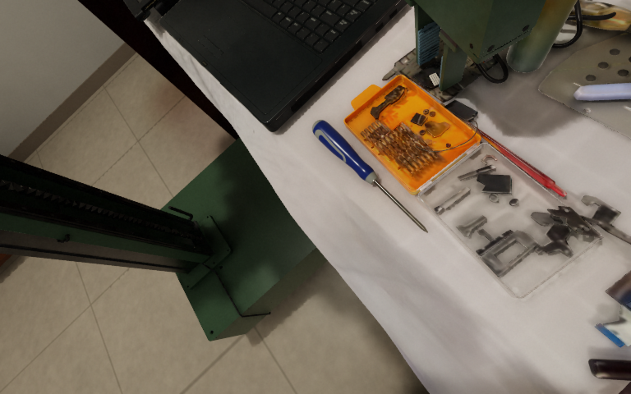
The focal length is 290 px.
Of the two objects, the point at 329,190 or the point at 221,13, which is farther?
the point at 221,13

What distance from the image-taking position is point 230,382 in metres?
1.05

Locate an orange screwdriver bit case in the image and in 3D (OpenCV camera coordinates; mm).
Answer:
(412,166), at (105, -33, 316)

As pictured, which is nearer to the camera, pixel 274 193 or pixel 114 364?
pixel 274 193

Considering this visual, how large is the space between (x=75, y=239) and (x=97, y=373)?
104.9 cm

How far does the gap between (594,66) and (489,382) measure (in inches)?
12.82

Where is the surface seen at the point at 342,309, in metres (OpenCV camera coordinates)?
(0.092, 0.387, 1.006)

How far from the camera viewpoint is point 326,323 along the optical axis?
1007 mm

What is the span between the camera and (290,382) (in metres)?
0.98

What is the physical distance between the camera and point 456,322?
0.27 meters

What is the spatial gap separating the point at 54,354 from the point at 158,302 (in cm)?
58.4

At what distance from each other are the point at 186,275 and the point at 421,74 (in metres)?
0.89

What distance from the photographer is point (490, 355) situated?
0.857 ft

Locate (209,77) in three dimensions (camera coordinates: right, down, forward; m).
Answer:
(-0.169, -0.191, 0.469)

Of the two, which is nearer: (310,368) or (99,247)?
(99,247)

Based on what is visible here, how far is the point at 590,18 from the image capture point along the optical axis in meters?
0.29

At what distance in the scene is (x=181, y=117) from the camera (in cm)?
156.3

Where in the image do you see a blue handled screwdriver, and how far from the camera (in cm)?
(366, 175), 31.6 cm

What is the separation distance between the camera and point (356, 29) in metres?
0.37
